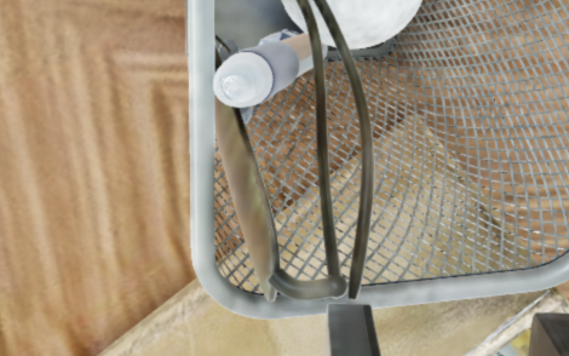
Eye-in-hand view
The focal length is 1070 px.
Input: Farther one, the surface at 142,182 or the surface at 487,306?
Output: surface at 142,182
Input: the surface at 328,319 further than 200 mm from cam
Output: No.
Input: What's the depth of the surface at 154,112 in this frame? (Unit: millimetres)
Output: 334
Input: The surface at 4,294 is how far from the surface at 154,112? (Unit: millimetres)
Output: 80
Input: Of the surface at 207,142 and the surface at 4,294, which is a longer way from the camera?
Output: surface at 4,294
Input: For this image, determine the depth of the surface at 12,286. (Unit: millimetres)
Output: 350
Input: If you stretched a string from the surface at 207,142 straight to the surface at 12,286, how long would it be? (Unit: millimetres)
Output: 162
